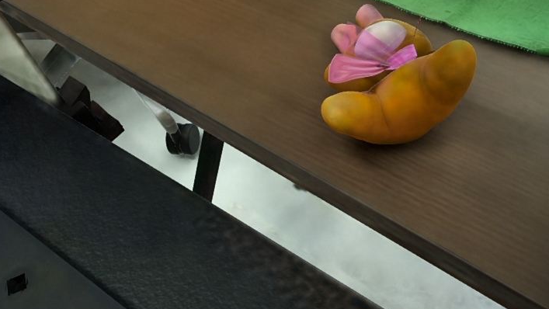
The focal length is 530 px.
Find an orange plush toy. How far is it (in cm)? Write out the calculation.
Position in the image: (387, 103)
Endpoints: (330, 64), (464, 95)
Size in pixels = sqrt((464 - 330)^2 + (95 - 64)^2) = 138 px
Real size ≈ 5.2 cm
Depth = focal length * real size / size in pixels = 530 * 5.2 / 138 = 20.0 cm
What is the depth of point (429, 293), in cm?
91.3
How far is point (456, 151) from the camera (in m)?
0.210
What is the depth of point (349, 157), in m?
0.215
